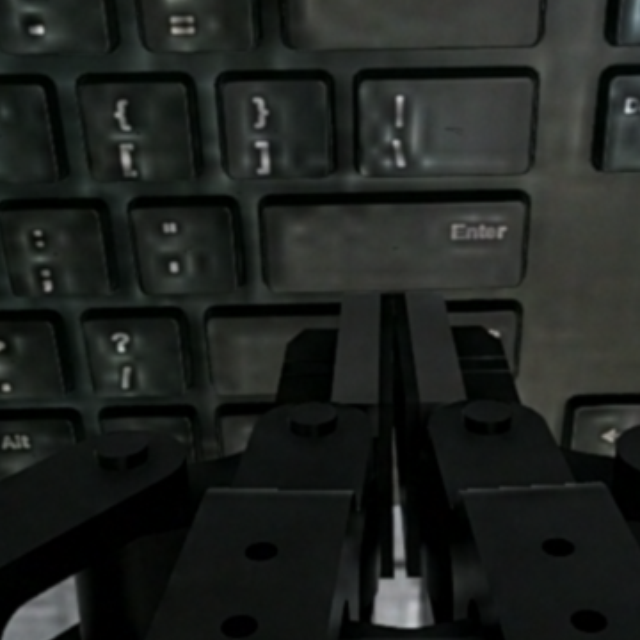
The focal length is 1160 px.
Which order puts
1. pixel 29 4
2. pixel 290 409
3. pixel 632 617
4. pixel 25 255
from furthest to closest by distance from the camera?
pixel 25 255
pixel 29 4
pixel 290 409
pixel 632 617

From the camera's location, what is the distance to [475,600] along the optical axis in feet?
0.292

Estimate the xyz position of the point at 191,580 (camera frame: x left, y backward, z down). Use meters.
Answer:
(0.009, -0.084, 0.019)

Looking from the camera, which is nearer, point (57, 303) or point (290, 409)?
point (290, 409)

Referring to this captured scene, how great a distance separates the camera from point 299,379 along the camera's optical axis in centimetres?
13.9

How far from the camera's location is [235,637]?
81mm

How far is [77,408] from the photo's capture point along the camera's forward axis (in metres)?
0.190

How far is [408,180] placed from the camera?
0.167 metres

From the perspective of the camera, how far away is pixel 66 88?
15.9cm

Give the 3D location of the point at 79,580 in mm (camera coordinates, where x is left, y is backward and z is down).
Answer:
(23, -113, 25)

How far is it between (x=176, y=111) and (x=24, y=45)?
0.070 ft

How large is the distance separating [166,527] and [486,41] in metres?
0.079

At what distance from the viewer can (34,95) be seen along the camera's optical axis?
0.516 ft

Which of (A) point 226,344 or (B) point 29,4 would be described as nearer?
(B) point 29,4

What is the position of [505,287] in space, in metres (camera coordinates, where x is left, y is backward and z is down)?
(-0.028, -0.174, -0.005)

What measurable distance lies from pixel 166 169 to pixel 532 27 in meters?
0.054

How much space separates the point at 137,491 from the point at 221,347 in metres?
0.075

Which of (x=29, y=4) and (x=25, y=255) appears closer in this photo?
(x=29, y=4)

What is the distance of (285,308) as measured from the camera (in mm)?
179

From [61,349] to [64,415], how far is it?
0.013 meters

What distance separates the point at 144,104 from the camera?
15.8 centimetres

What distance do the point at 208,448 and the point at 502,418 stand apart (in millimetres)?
90

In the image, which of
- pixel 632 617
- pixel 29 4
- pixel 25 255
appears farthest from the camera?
pixel 25 255
